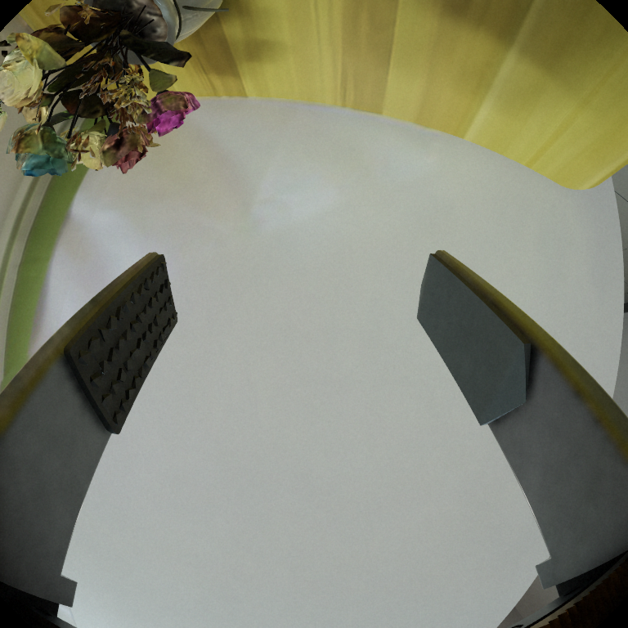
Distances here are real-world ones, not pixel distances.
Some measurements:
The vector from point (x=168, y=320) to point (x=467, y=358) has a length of 8.7 cm.
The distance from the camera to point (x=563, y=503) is 2.9 cm.
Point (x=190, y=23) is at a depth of 11.1 cm.
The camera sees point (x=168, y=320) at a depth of 8.5 cm.
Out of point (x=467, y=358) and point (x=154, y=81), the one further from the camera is point (x=154, y=81).
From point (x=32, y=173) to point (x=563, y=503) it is 24.1 cm.
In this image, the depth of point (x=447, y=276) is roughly 7.5 cm.
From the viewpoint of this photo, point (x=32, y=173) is 9.5 cm away.
